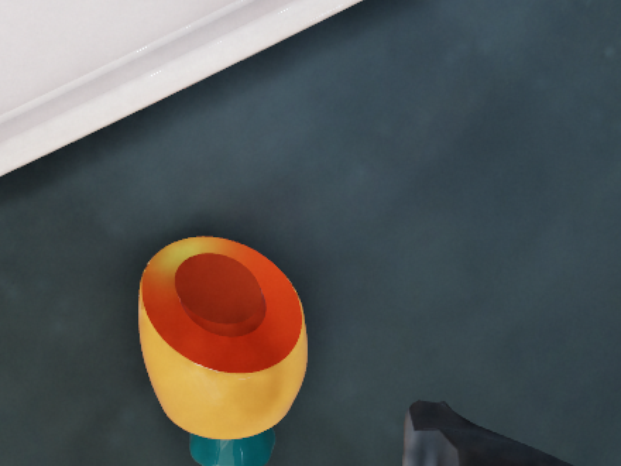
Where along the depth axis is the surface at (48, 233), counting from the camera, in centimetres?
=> 13.7
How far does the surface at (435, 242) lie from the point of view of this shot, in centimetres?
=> 15.2
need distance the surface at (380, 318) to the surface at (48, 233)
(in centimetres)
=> 8.6
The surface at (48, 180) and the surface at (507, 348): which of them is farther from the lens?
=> surface at (507, 348)
